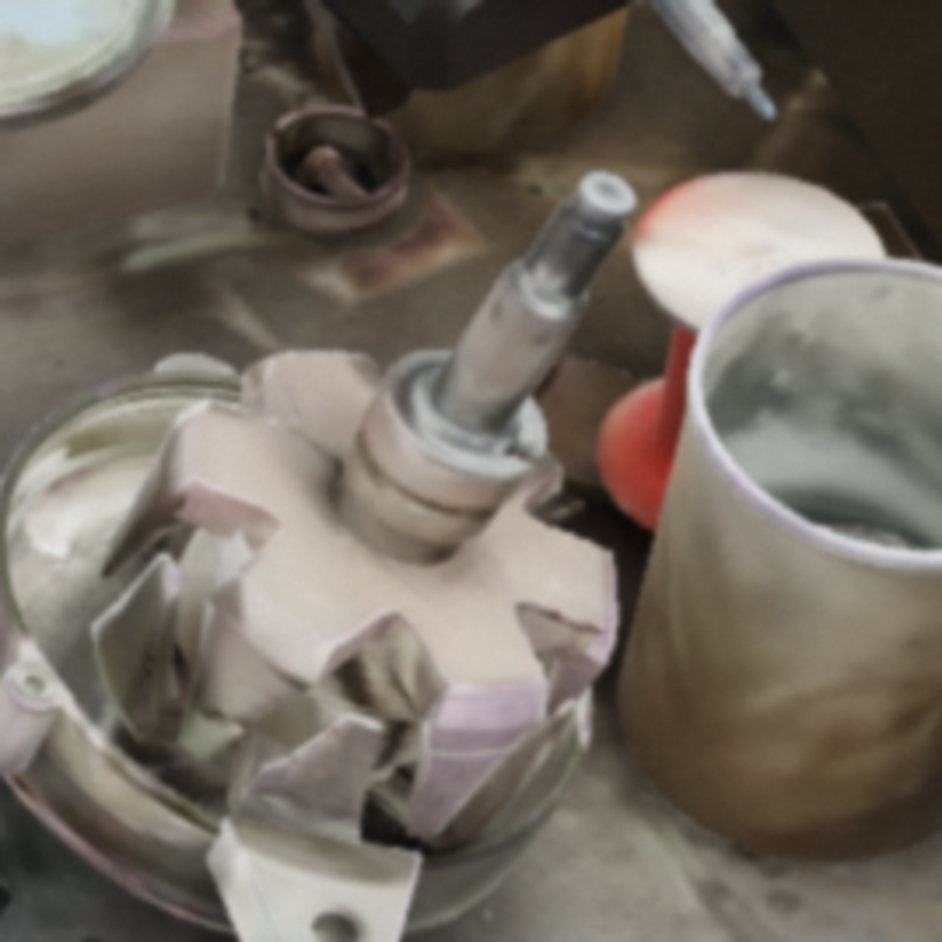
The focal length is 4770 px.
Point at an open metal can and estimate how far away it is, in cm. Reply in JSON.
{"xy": [761, 684], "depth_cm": 99.2}
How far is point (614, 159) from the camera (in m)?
1.17
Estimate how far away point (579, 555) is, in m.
0.96
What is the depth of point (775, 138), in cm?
117.7
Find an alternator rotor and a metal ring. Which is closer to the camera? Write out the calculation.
Alternator rotor: pixel (390, 656), depth ≈ 93.2 cm
Metal ring: pixel (386, 148), depth ≈ 115.6 cm
Compare the depths: 93.2 < 115.6
Closer to the camera: alternator rotor
